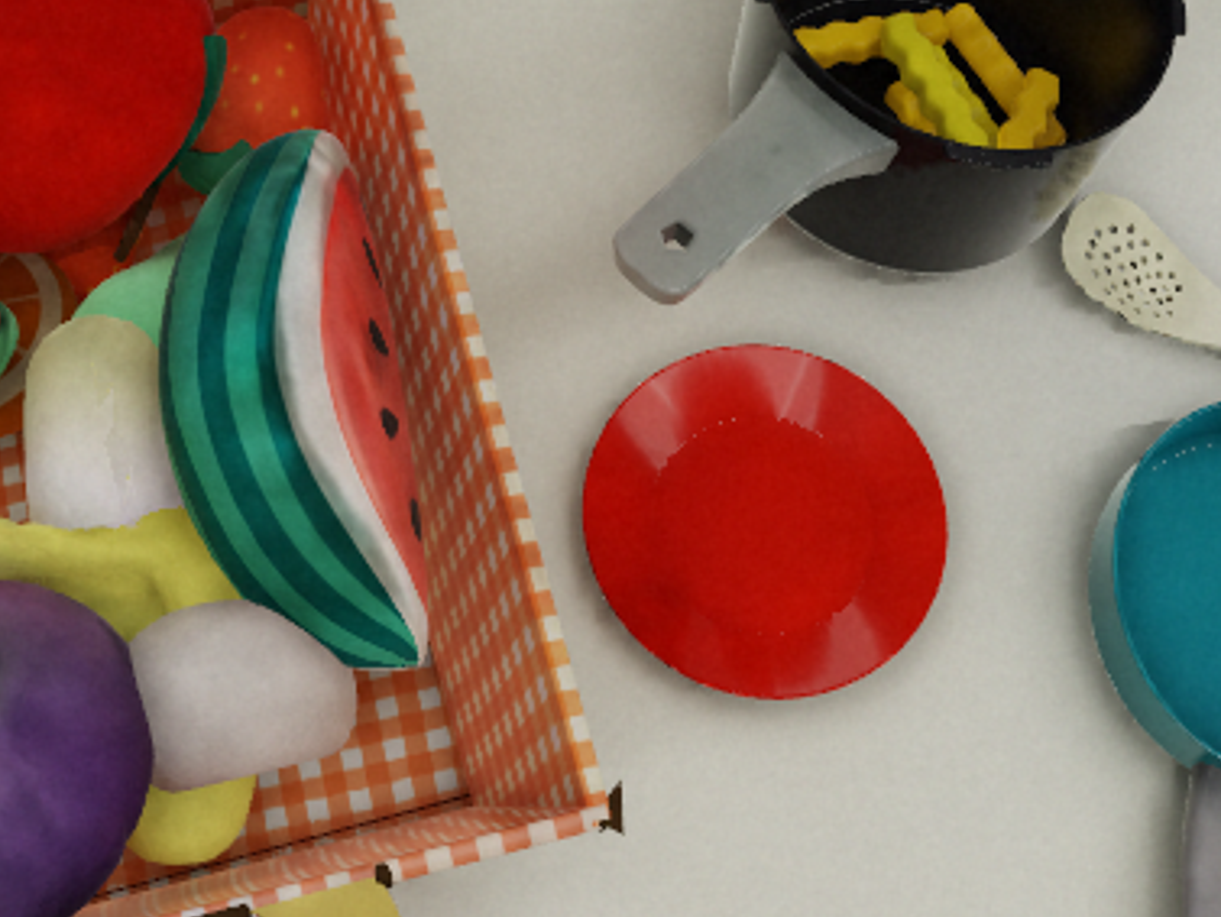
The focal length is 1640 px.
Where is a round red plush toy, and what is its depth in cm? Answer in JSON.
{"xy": [30, 98], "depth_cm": 33.5}
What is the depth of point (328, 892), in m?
0.31
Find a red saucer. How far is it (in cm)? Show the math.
Pixel: (782, 575)
Edge pixels: (635, 390), (896, 652)
Size in the image = √((896 − 635)² + (652 − 390)²) = 370 px
Real size ≈ 9.9 cm
Distance = focal length × real size / size in the image = 1640 × 9.9 / 370 = 43.9 cm
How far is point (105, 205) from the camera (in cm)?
36.5
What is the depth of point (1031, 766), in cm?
43.5
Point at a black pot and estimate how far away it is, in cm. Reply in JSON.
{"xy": [1093, 21], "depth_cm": 44.2}
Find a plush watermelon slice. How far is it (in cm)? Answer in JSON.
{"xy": [286, 290], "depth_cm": 34.0}
